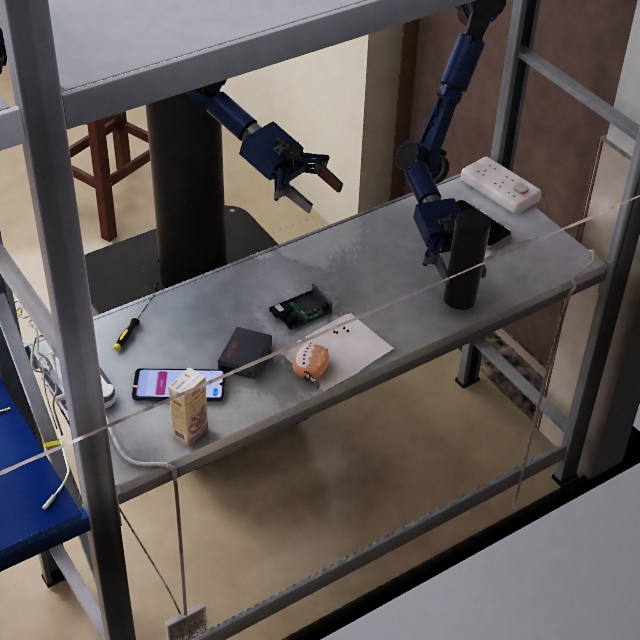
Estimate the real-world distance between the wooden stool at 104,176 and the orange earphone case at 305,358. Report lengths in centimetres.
145 cm.
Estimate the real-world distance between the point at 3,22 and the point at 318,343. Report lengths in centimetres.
103 cm.
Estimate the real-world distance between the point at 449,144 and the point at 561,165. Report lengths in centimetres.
45 cm.
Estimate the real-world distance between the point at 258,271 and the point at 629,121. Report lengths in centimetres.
78 cm.
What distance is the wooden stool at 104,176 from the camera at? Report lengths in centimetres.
344 cm.
